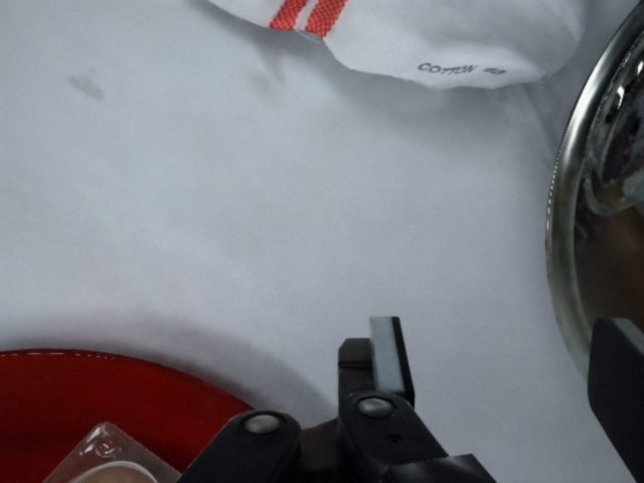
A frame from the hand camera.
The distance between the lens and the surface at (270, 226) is 30 cm.
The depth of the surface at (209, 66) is 28 cm.
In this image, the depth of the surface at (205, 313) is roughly 31 cm.
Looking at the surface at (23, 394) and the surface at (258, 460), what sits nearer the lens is the surface at (258, 460).
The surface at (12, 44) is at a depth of 27 cm.
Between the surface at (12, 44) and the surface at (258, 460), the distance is 22 cm.
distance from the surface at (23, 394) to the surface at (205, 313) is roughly 8 cm
